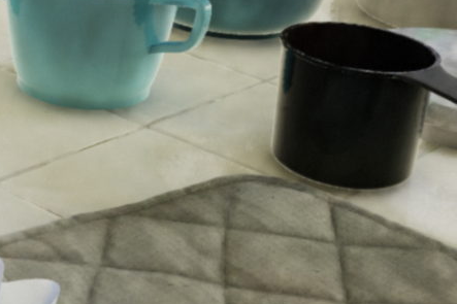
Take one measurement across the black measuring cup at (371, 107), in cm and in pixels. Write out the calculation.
True size ≈ 7.1 cm
Opposite edges: (275, 100), (427, 112)
Size in the image = √((427 - 275)² + (112 - 100)²) = 152 px
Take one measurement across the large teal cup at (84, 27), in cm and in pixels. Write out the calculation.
True size ≈ 10.4 cm
Opposite edges: (7, 21), (204, 37)
Size in the image = √((204 - 7)² + (37 - 21)²) = 198 px
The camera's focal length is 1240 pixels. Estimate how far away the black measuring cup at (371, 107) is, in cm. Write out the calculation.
Distance = focal length · true size / size in the image = 1240 · 7.1 / 152 = 57.9 cm
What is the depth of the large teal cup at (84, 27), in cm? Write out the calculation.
Distance = focal length · true size / size in the image = 1240 · 10.4 / 198 = 65.1 cm
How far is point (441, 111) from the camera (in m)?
0.65
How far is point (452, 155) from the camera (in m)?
0.64
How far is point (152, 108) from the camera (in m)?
0.66
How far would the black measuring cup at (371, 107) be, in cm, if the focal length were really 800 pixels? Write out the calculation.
Distance = focal length · true size / size in the image = 800 · 7.1 / 152 = 37.4 cm
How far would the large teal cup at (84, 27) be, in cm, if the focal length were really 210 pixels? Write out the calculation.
Distance = focal length · true size / size in the image = 210 · 10.4 / 198 = 11.0 cm
